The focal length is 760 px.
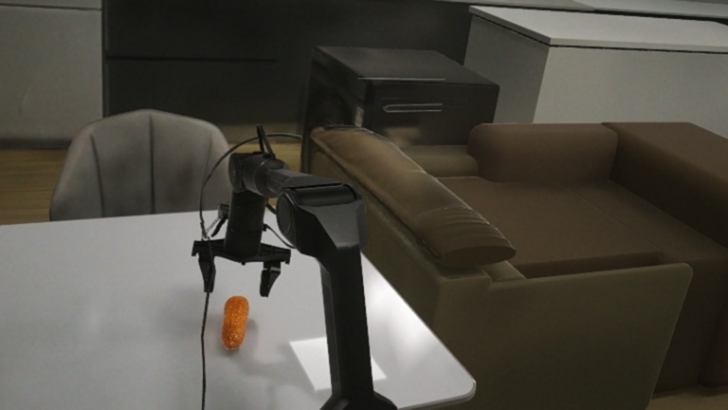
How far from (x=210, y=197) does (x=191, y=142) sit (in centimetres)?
14.6

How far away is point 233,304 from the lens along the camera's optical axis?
131.1cm

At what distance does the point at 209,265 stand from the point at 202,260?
18 mm

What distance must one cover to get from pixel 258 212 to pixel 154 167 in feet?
2.581

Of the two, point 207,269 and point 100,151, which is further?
point 100,151

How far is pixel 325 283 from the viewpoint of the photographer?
0.899m

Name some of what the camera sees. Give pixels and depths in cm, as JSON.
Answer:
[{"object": "orange corn", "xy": [235, 336], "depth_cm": 124.8}]

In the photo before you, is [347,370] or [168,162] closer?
[347,370]

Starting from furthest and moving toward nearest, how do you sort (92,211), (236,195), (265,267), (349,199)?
(92,211), (265,267), (236,195), (349,199)

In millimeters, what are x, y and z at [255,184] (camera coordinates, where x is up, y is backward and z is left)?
(29, -1070, 152)

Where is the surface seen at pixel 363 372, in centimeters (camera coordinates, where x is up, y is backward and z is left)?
(-19.4, -88.5, 0.1)

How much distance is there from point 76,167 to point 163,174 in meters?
0.210

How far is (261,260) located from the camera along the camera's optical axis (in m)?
1.216

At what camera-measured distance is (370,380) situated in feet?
2.914

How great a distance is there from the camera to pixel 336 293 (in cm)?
88.1

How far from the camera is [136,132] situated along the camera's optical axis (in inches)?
72.72

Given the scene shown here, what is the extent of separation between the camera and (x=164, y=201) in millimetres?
1875

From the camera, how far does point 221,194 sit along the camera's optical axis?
1.847 metres
